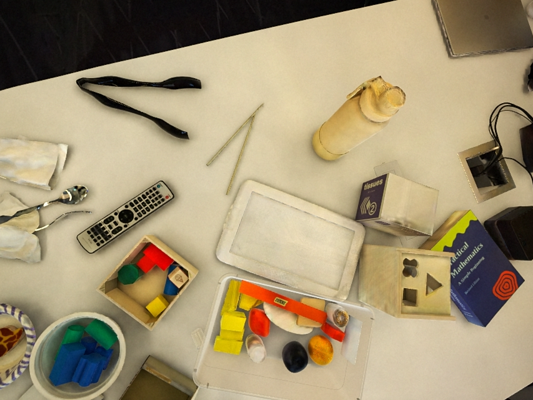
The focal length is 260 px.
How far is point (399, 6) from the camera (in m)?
0.793
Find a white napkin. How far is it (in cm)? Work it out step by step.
Pixel: (15, 165)
Edge pixels: (22, 184), (32, 139)
Span in pixels = √((32 - 22)² + (184 - 139)²) = 46 px
Actual span ≈ 9.9 cm
Depth = focal length · actual span / span in pixels = 260 · 9.9 / 46 = 56.0 cm
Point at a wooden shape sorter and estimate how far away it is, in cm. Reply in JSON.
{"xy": [378, 281], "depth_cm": 57.5}
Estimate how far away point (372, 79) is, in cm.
45.1
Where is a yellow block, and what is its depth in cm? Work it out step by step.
Pixel: (227, 319)
Edge pixels: (221, 318), (244, 322)
Span in pixels = √((244 - 221)² + (322 - 318)²) = 23 px
Actual span ≈ 5.1 cm
Depth = focal length · actual span / span in pixels = 260 · 5.1 / 23 = 57.7 cm
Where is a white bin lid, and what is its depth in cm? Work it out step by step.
Pixel: (272, 225)
Edge pixels: (226, 217), (356, 264)
Span in pixels = √((356 - 226)² + (264 - 217)²) = 138 px
Actual span ≈ 34.3 cm
Depth = focal length · actual span / span in pixels = 260 · 34.3 / 138 = 64.6 cm
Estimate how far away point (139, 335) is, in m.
0.543
